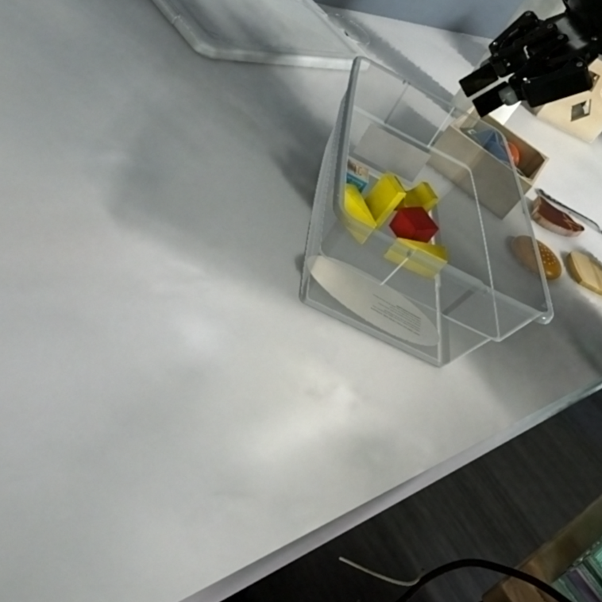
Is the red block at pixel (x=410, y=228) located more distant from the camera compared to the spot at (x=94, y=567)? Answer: yes
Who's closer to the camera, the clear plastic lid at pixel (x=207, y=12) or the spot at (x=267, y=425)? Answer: I'd say the spot at (x=267, y=425).
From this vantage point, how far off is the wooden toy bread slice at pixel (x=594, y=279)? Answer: Its depth is about 0.879 m.
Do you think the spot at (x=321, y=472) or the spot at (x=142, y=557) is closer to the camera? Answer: The spot at (x=142, y=557), it seems.
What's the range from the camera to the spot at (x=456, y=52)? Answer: 1.321 m or so.
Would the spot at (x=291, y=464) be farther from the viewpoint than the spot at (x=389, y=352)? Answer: no
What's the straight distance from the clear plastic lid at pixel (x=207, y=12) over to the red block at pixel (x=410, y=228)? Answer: About 0.426 m, straight-line.
